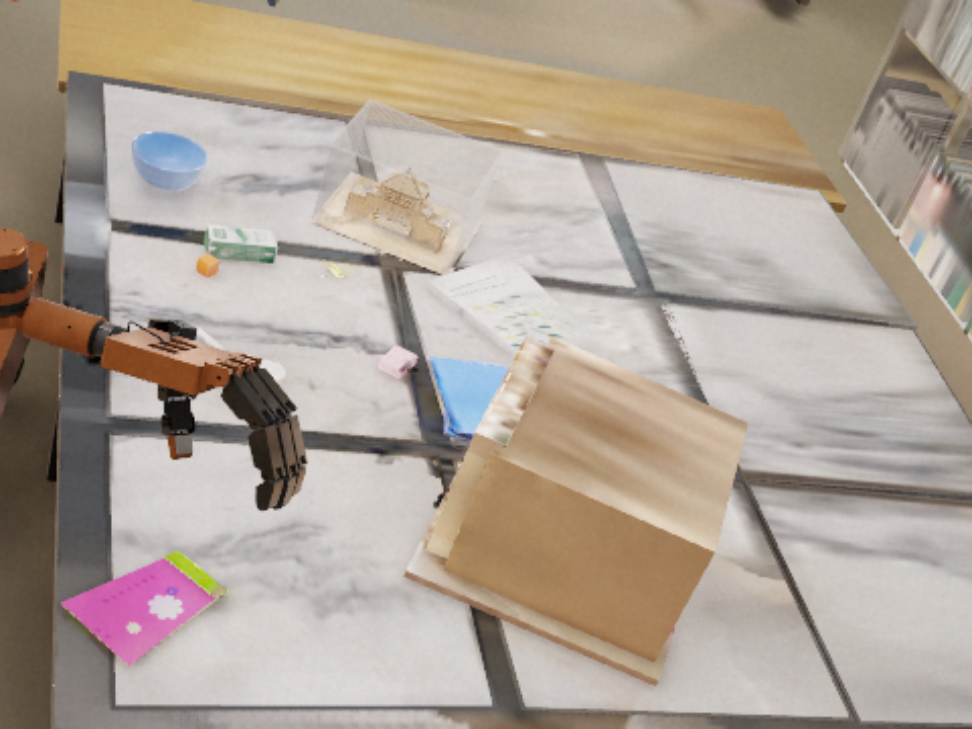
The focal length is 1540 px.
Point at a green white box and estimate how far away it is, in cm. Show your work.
Location: (248, 241)
Edges: (204, 240), (277, 247)
Apparent size = √((277 − 204)² + (247 − 240)²) = 73 px
Actual size ≈ 13.6 cm
Distance = focal length × actual size / apparent size = 1540 × 13.6 / 73 = 286.9 cm
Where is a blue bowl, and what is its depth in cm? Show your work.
Location: (171, 156)
Edges: (133, 160), (208, 160)
Apparent size = 208 − 133 = 75 px
Actual size ≈ 15.4 cm
Distance = focal length × actual size / apparent size = 1540 × 15.4 / 75 = 316.2 cm
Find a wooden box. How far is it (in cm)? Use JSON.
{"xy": [588, 464], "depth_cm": 227.0}
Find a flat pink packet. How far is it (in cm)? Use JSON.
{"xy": [152, 616], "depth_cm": 213.7}
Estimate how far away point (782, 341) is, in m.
3.264
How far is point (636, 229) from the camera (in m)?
3.473
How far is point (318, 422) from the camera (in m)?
2.593
